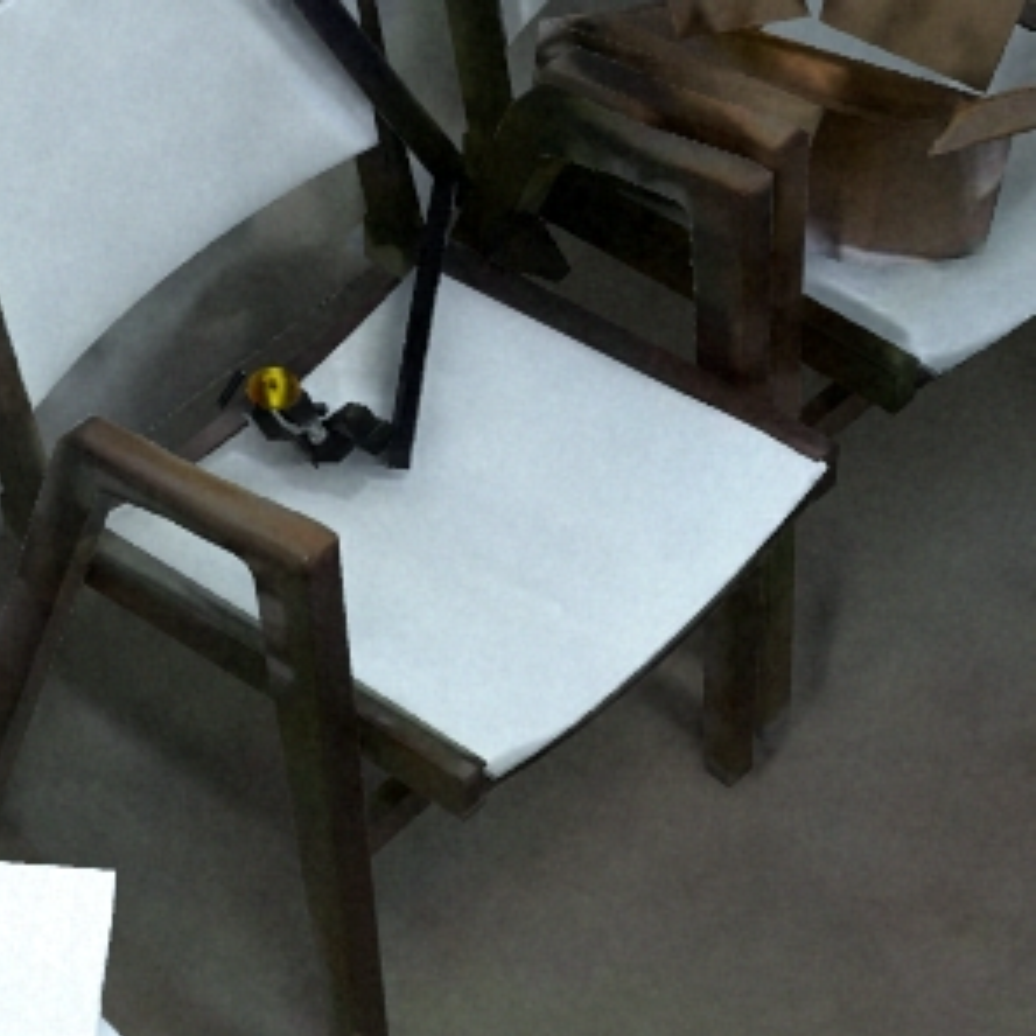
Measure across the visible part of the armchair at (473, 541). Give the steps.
Physical size ≈ 59.9 cm
Opposite edges: (10, 585), (804, 510)
Size in the image = √((804 - 10)² + (585 - 510)²) = 798 px
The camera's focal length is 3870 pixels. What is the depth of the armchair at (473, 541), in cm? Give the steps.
Depth = focal length · physical size / size in the image = 3870 · 59.9 / 798 = 290.5 cm
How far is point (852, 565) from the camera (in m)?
3.440
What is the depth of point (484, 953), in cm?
317.1
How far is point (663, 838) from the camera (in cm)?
324.8
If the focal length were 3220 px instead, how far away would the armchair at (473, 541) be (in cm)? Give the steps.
Depth = focal length · physical size / size in the image = 3220 · 59.9 / 798 = 241.7 cm
